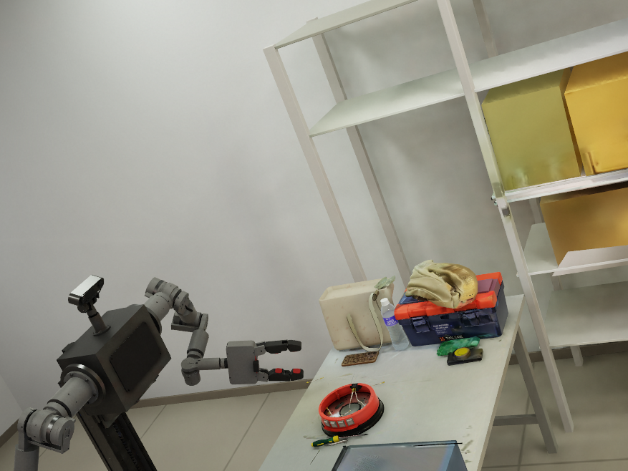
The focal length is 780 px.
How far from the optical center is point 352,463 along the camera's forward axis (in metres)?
2.324

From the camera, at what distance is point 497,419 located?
343.3 centimetres

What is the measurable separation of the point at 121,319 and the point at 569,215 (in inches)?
68.56

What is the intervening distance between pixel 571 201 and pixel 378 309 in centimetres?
85.5

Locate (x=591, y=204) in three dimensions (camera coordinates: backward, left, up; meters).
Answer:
(-3.000, -1.054, 0.118)

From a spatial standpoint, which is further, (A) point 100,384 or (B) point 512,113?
(B) point 512,113

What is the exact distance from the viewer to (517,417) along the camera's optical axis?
11.123 ft

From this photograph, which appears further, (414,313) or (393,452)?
(414,313)

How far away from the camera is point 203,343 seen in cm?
325.0

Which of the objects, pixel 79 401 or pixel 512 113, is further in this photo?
pixel 512 113

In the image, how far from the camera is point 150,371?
2.778 meters

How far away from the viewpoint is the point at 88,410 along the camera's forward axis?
8.854 feet

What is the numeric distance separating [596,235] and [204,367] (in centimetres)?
162.1

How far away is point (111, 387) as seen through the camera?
8.538 feet

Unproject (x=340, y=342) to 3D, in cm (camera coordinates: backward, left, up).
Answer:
(-327.9, -11.1, -45.0)

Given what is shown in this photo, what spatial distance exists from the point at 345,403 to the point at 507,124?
121.3cm

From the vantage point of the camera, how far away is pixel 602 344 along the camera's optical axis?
3.880 meters
